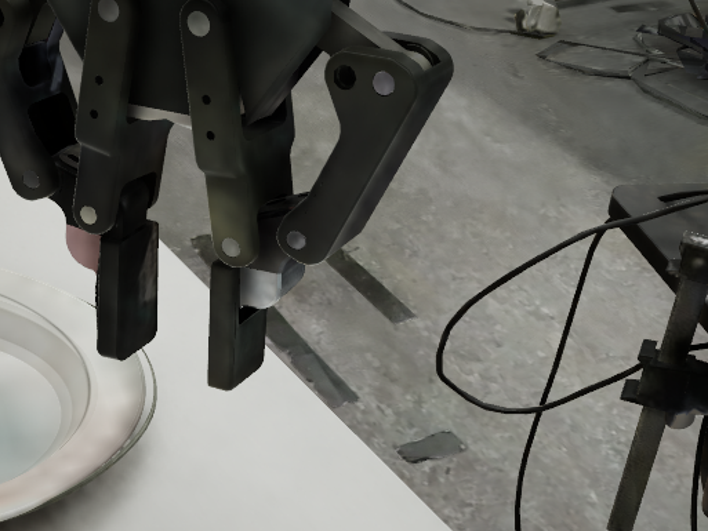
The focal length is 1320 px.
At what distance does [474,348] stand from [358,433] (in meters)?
0.307

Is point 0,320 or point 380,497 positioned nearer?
point 380,497

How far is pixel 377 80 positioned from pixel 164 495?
21.4 cm

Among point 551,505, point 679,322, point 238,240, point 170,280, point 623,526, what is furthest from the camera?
point 551,505

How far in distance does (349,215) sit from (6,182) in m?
0.355

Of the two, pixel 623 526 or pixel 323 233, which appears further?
pixel 623 526

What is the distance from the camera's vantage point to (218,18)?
0.314 m

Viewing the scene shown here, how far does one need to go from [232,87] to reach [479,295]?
26.11 inches

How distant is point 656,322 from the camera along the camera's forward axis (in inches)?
88.40

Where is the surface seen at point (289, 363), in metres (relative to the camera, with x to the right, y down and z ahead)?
(-0.099, 0.149, 2.015)

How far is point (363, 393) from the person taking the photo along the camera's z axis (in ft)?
6.476

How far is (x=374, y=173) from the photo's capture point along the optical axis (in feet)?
1.035

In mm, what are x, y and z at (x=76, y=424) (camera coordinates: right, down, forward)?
(-100, 57, 477)

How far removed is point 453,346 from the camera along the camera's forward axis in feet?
6.914

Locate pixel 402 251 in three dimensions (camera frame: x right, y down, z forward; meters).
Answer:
(0.085, -0.024, 2.337)

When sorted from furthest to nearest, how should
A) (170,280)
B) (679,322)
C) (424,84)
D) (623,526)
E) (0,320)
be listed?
(623,526)
(679,322)
(170,280)
(0,320)
(424,84)

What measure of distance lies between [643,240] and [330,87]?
0.668m

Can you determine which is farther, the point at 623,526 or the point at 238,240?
the point at 623,526

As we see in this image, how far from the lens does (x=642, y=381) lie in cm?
90.5

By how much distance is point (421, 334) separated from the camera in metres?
2.126

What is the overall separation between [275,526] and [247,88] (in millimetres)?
190

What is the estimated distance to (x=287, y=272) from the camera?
34.5 cm

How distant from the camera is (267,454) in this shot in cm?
49.0
